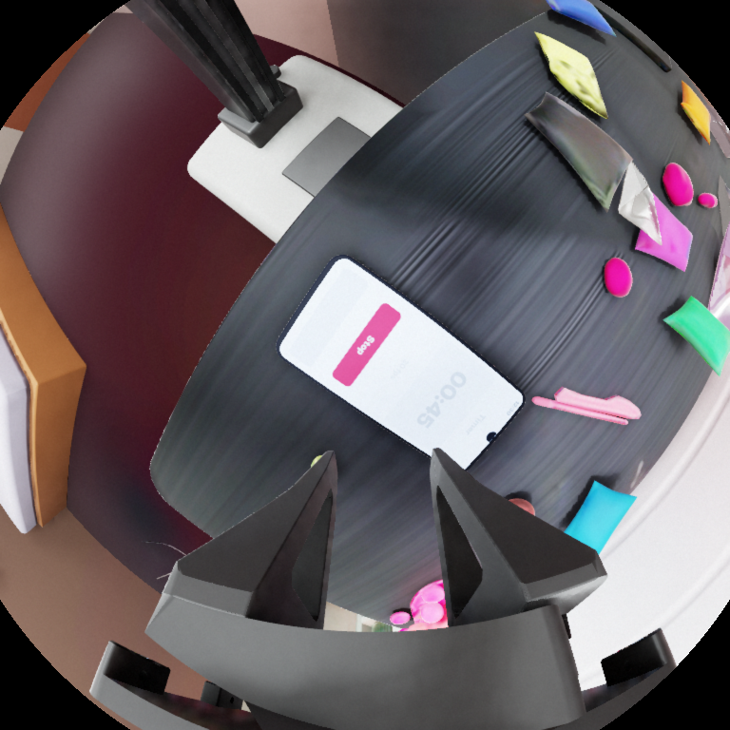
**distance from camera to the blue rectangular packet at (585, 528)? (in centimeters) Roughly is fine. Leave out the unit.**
17

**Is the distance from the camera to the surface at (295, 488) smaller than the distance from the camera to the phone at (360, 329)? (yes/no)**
Yes

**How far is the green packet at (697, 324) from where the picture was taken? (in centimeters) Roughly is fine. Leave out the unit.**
12

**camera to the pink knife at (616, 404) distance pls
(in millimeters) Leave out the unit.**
172

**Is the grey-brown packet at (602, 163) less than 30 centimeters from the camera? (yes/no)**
Yes

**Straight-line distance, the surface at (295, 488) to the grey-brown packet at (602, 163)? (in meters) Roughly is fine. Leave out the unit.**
0.24

